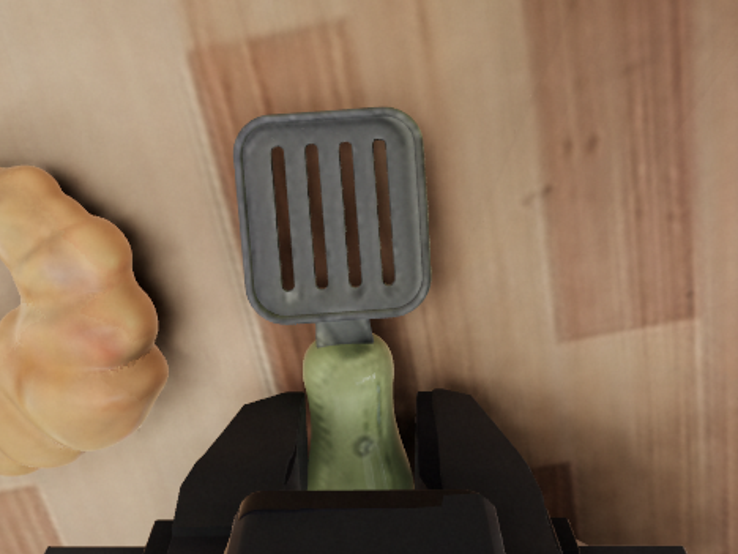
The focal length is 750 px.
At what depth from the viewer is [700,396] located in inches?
6.39

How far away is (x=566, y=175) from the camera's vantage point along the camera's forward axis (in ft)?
0.466

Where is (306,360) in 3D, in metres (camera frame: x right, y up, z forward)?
(-0.012, -0.016, 0.144)

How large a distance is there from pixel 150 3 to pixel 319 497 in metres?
0.091

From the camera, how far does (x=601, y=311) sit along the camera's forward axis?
15.4 centimetres

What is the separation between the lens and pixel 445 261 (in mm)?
148

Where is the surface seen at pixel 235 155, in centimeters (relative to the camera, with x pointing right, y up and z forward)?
(-2.4, 2.2, 13.4)

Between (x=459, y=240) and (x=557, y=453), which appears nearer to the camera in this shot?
(x=459, y=240)

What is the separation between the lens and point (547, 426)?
0.164 meters

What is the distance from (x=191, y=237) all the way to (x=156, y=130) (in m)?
0.022

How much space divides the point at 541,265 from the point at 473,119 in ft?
0.108

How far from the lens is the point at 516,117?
13.7 centimetres

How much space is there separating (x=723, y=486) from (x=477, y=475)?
0.085m

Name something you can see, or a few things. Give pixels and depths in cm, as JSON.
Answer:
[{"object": "croissant", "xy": [67, 272], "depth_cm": 12.6}]

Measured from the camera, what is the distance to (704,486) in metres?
0.172

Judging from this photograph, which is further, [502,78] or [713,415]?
[713,415]

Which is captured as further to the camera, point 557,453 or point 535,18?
point 557,453

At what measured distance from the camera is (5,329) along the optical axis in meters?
0.133
